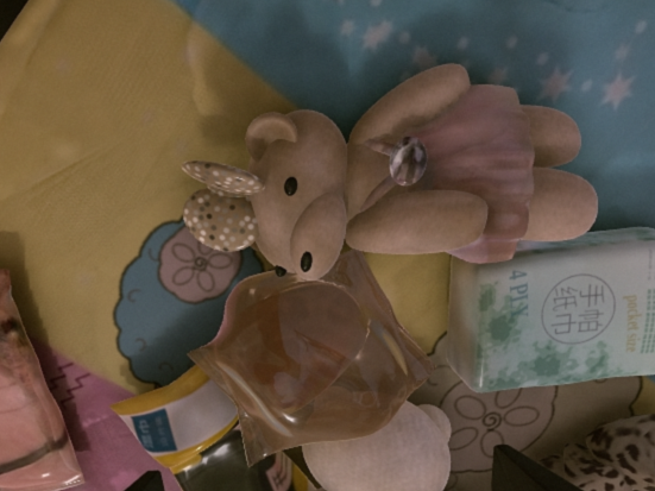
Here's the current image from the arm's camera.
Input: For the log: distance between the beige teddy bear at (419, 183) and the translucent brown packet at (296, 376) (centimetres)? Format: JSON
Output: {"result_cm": 6.7}
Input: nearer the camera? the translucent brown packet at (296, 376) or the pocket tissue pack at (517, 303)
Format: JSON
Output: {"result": "translucent brown packet"}
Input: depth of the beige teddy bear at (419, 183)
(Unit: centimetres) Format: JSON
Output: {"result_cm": 13.0}
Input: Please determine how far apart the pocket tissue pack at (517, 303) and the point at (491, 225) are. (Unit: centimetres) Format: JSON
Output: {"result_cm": 3.8}
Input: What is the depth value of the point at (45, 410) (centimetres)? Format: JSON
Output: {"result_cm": 16.2}
